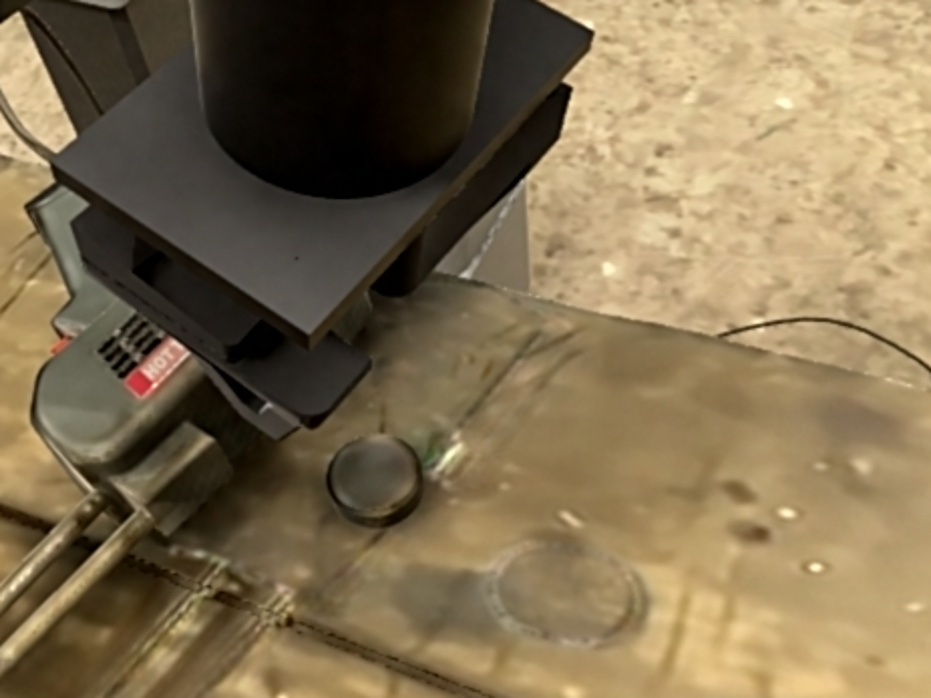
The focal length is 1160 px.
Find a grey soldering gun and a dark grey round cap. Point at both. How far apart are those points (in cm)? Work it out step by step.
Grey soldering gun: pixel (141, 447), depth ≈ 35.5 cm
Dark grey round cap: pixel (364, 487), depth ≈ 37.6 cm
Gap across the image ≈ 6.9 cm
Depth gap = 37.6 - 35.5 = 2.1 cm
Total distance = sqrt(gap across the image^2 + depth gap^2) = sqrt(6.9^2 + 2.1^2) = 7.2 cm
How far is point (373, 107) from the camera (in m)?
0.207
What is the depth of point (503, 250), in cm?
136.1
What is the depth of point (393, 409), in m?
0.407
